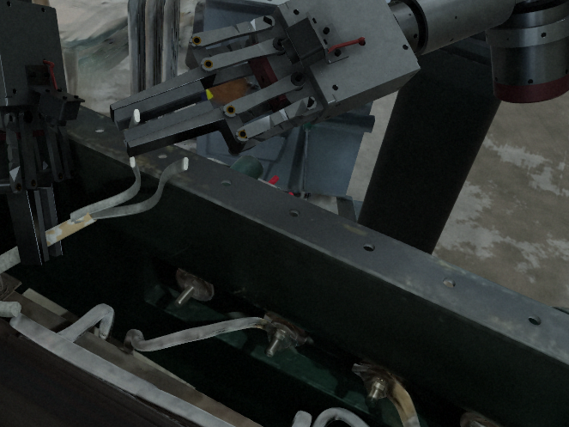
Input: What's the z-distance of the spot at pixel 493,294 from the camera, in mm?
Output: 468mm
Input: how far is the spot at pixel 6,277 from the bent white tube at 55,233 in real life
I need it in mm.
Output: 160mm
Input: I need to know if the spot at pixel 199,344 is closer than 400mm to the camera.
Output: no
Input: Which of the bent white tube at 55,233 and the spot at pixel 467,54 is at the greater distance from the camera?
Output: the spot at pixel 467,54
Input: Find the distance between the spot at pixel 366,126 and the camera. I need it in mm.
Output: 1579mm
Input: the depth at the spot at pixel 195,260, in mm?
Output: 562mm
